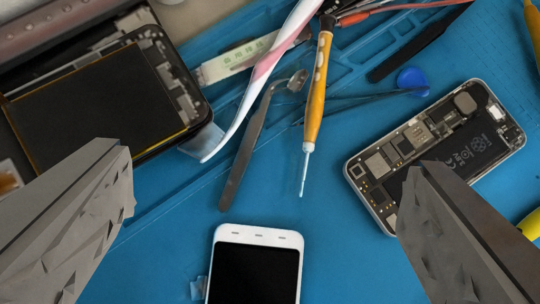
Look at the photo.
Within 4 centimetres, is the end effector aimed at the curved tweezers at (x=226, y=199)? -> no
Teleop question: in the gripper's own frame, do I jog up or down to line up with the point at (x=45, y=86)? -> down
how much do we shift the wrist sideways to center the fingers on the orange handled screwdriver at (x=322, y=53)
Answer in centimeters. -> 3.1 to the right
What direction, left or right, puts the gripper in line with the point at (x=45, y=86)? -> left
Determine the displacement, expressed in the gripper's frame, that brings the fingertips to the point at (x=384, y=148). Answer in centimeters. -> 7.4 to the right; 6.4 down; 17.9 forward
